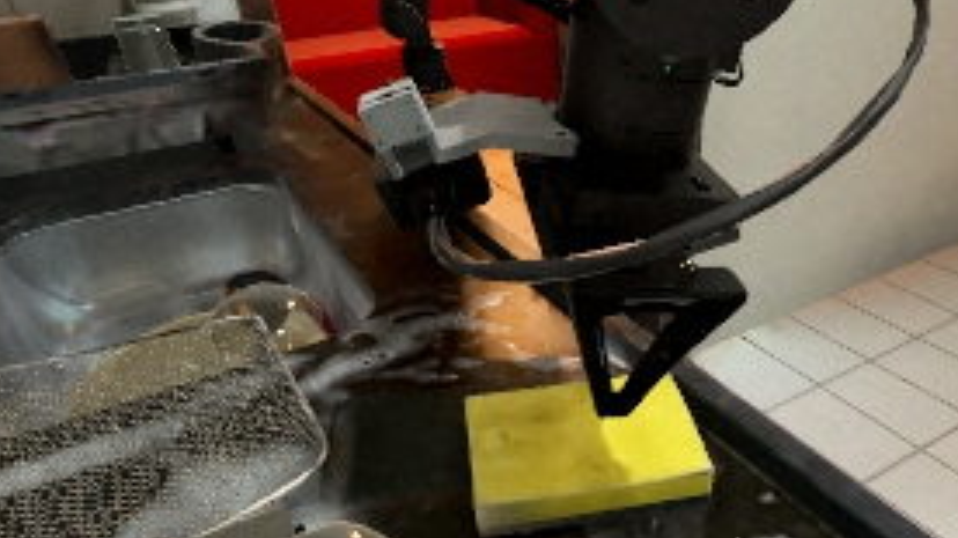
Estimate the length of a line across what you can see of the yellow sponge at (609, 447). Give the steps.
Real span ≈ 11.4 cm
Edge pixels: (472, 467), (697, 435)
Span in pixels = √((697 - 472)² + (467 - 435)²) = 227 px
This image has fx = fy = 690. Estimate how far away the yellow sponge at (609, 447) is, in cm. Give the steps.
Depth = focal length · real span / span in pixels = 690 · 11.4 / 227 = 34.7 cm
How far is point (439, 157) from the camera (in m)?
0.25
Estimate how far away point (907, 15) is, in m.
1.76
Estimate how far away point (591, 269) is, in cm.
17.6
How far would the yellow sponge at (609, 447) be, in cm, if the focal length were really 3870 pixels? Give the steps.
Depth = focal length · real span / span in pixels = 3870 · 11.4 / 227 = 194.4 cm
